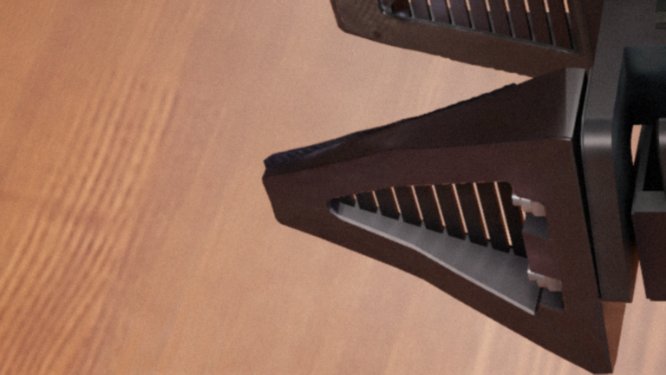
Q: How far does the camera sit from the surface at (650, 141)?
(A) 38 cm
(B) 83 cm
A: (A) 38 cm
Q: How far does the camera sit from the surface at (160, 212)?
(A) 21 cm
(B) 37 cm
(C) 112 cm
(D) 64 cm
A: (D) 64 cm
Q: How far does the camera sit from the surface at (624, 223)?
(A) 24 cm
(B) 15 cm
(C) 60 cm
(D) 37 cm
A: (D) 37 cm
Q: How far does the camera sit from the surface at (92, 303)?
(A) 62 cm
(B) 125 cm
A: (A) 62 cm
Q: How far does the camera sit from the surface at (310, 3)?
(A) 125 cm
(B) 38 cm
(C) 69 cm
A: (C) 69 cm
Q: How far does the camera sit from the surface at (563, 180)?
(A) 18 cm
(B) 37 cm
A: (B) 37 cm
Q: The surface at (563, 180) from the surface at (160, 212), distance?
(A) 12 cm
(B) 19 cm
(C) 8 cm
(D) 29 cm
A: (D) 29 cm
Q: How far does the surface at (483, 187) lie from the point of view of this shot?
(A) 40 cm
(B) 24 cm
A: (A) 40 cm
